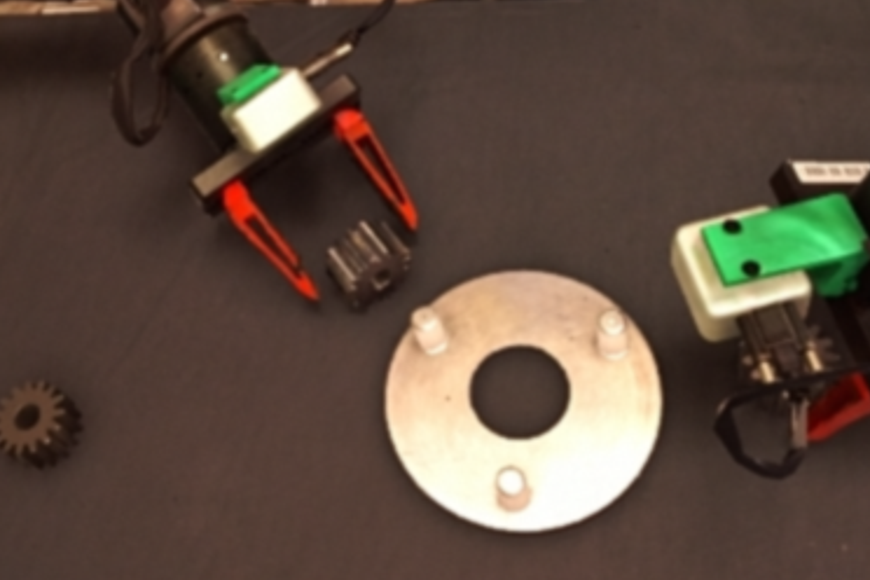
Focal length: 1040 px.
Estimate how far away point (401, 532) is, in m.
0.50
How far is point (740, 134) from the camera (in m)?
0.59
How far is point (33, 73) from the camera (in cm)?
75.8
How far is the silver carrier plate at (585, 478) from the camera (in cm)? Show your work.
Actual size ≈ 13.6 cm
Edges: (386, 403), (661, 403)
Size in the image = 661 - 386 = 275 px
Distance = focal length · actual size / size in the image = 1040 · 13.6 / 275 = 51.4 cm
